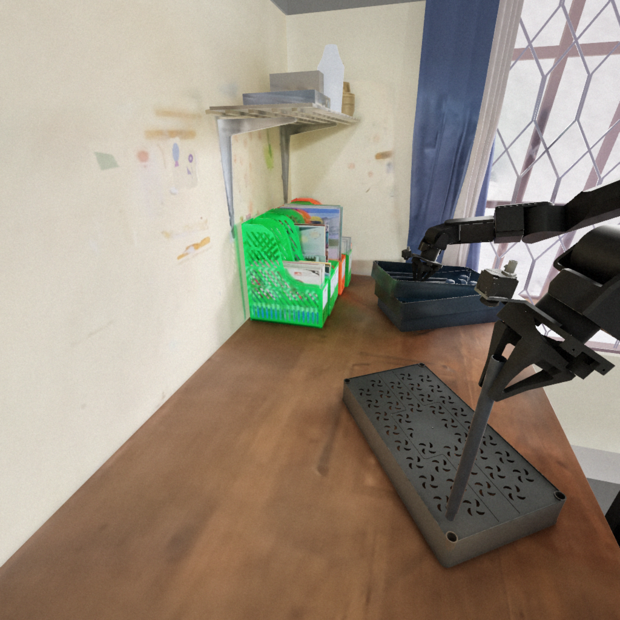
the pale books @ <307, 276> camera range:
109.7cm
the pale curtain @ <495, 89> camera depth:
115.3cm
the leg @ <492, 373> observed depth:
36.9cm
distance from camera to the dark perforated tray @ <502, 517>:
51.5cm
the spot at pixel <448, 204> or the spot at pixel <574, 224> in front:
The spot at pixel <574, 224>
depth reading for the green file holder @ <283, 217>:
121.9cm
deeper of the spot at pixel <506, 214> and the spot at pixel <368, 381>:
The spot at pixel <506, 214>
